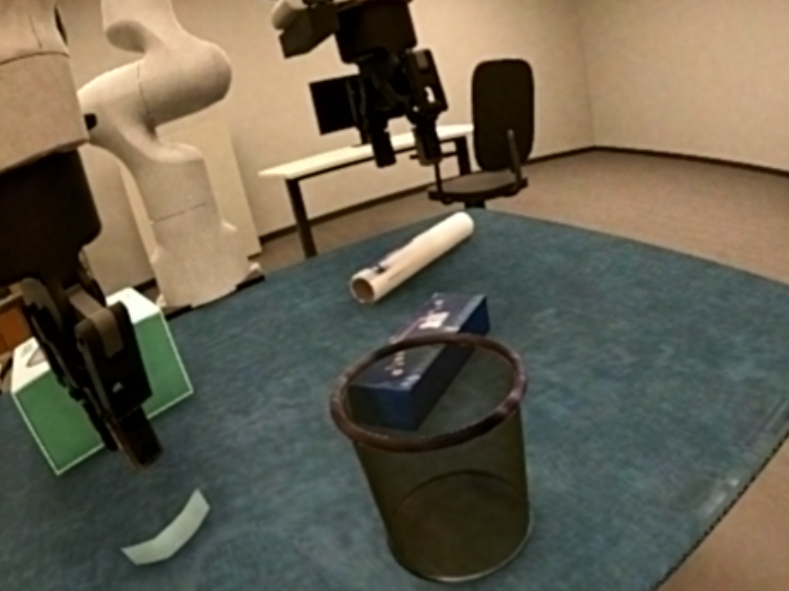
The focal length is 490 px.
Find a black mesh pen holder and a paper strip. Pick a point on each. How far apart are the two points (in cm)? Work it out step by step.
Black mesh pen holder: at (439, 409), depth ~ 27.7 cm
Paper strip: at (177, 530), depth ~ 28.0 cm
Offset in the image plane ~ 18.6 cm
Depth offset = 28.0 - 27.7 = 0.3 cm
Total distance = sqrt(offset in the image plane**2 + depth offset**2) = sqrt(18.6**2 + 0.3**2) = 18.6 cm
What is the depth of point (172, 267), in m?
0.663
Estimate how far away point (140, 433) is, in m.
0.234
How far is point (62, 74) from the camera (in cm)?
15.4
